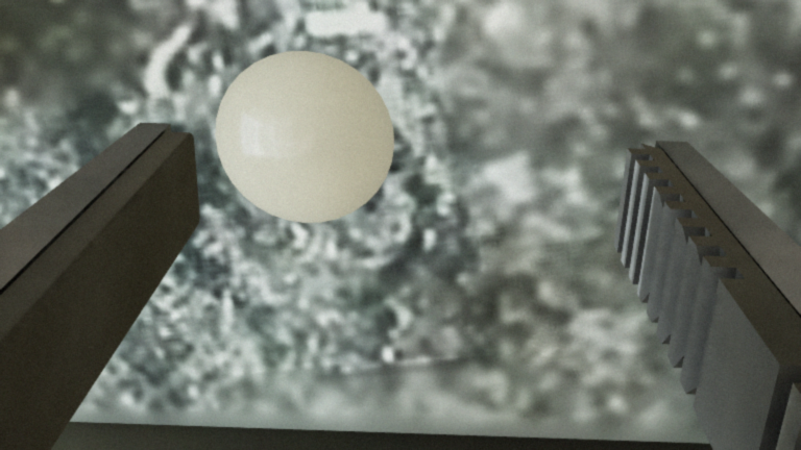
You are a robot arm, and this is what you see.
Query: How far forward must the end effector still travel before its fingertips draw even with the spot at (240, 170)? Answer in a sentence.
Result: Measured along the approach axis, the fingertips are short of the spot at (240, 170) by 1.4 inches.
Query: Looking down the gripper's axis, how far ahead of the tips is the spot at (22, 197)? Answer in a sentence.
Result: Depth-wise, along the approach, the spot at (22, 197) lies in front of the fingers by 1.6 inches.
Query: lateral offset of the spot at (22, 197) from the gripper fingers? Answer in a sentence.
Result: I need to move sideways to line up with the spot at (22, 197), and the move is 2.7 inches to the left.
Query: The spot at (45, 110) sits on which side of the fingers, left or right? Answer in a sentence.
Result: The side of the gripper that the spot at (45, 110) is on is the left.
Query: Which way is the spot at (240, 170) from the fingertips, left or right, and how far? Answer in a sentence.
Result: I need to move sideways to line up with the spot at (240, 170), and the move is 1.1 inches to the left.
Query: How far in front of the tool tip does the spot at (45, 110) sit along the approach axis, ignoring sideways offset? Answer in a sentence.
Result: Counting only the direction the gripper points, the spot at (45, 110) is ahead of the jaw tips by 1.6 inches.
Query: Camera frame question: should the TCP go up or down to point at the spot at (22, 197)? Answer in a sentence.
Result: The gripper, to aim squarely at the spot at (22, 197), must move in the image down.
